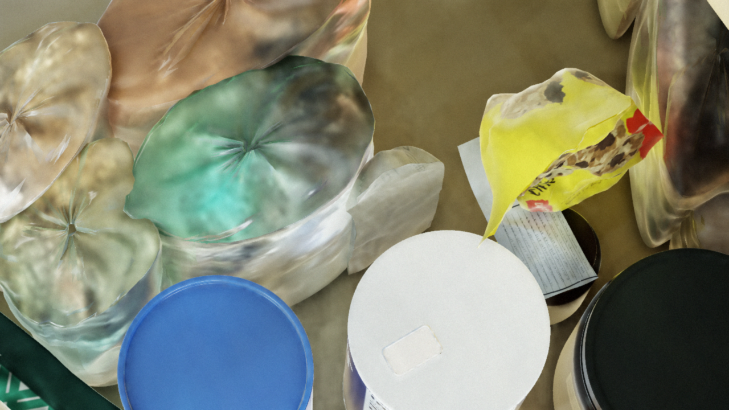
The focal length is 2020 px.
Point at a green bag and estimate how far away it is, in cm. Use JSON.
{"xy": [242, 197], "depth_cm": 81.6}
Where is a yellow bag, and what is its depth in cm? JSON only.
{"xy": [529, 131], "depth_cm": 79.4}
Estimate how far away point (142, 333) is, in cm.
76.7
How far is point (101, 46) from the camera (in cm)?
82.0
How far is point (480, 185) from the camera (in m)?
0.898
